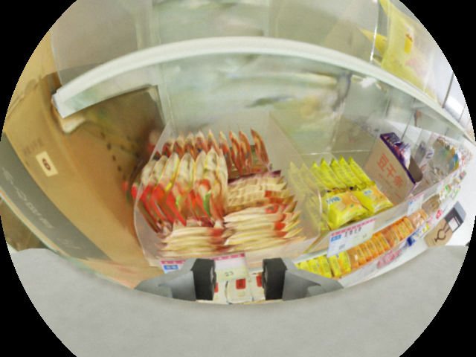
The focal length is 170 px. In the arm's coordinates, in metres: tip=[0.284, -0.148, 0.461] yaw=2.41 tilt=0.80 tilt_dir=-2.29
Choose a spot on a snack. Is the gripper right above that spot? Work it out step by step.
Snack: pixel (219, 195)
Where the gripper would land: (240, 306)
Offset right in the image ≈ -0.027 m
Offset up in the image ≈ 0.123 m
Image right, in the arm's axes = (cos(yaw), sin(yaw)) = (cos(2.41), sin(2.41)) = (-0.744, 0.668)
Image up, in the arm's axes = (-sin(yaw), cos(yaw)) = (-0.668, -0.744)
Move = offset right × image right + offset up × image up = -0.027 × (-0.744, 0.668) + 0.123 × (-0.668, -0.744) = (-0.062, -0.110) m
New position = tip + move = (0.284, -0.148) + (-0.062, -0.110) = (0.222, -0.258) m
Distance to move = √((-0.062)² + (-0.110)²) = 0.126 m
Lined up (within 0.02 m)? 0.126 ≥ 0.02, so no
